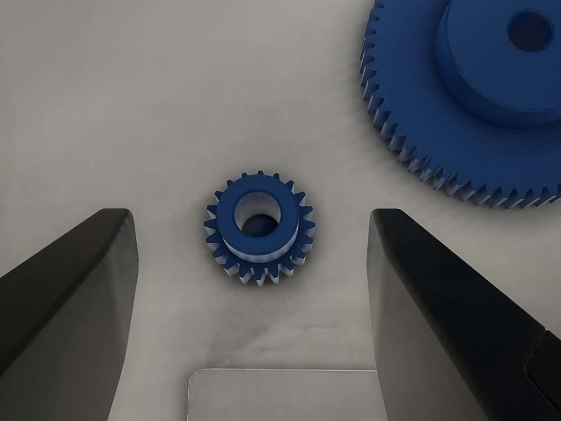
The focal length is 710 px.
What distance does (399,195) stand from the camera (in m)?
0.153

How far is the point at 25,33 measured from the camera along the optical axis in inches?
6.37

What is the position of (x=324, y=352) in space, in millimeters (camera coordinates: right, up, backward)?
(9, -29, -146)

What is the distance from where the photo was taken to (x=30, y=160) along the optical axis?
6.12 inches

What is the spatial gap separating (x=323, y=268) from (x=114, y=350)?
0.067 metres

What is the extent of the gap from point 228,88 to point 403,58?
0.127ft

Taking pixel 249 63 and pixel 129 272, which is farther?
pixel 249 63

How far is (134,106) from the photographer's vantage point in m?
0.158

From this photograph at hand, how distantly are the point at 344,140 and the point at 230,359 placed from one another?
0.053m

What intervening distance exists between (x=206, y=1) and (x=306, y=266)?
65 mm

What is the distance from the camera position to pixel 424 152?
145 mm

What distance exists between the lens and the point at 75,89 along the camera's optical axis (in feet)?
0.521

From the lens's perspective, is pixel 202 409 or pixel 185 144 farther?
pixel 185 144

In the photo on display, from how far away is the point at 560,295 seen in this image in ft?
0.487

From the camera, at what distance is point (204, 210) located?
0.153 metres

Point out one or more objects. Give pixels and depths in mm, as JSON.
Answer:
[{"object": "small blue gear", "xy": [292, 210], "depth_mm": 131}]

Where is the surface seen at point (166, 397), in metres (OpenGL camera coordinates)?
(-0.023, -0.038, -0.145)

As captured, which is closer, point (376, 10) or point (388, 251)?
point (388, 251)
